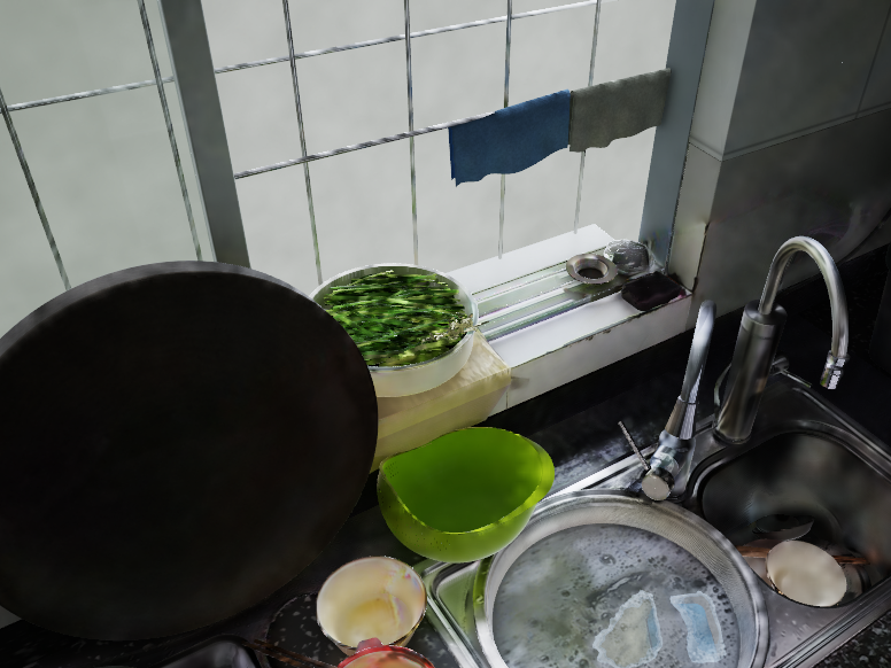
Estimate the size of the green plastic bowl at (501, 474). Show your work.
Real size: about 21.8 cm
Opposite edges: (388, 526), (552, 460)
Size in pixels = sqrt((552 - 388)^2 + (526 - 460)^2) = 177 px
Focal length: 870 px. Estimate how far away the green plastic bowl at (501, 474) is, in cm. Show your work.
Depth = focal length * real size / size in pixels = 870 * 21.8 / 177 = 107.2 cm
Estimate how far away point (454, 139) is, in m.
1.019
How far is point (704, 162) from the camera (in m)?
1.180
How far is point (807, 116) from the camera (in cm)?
120.8
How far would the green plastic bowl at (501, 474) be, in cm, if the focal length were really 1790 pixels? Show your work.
Depth = focal length * real size / size in pixels = 1790 * 21.8 / 177 = 220.5 cm
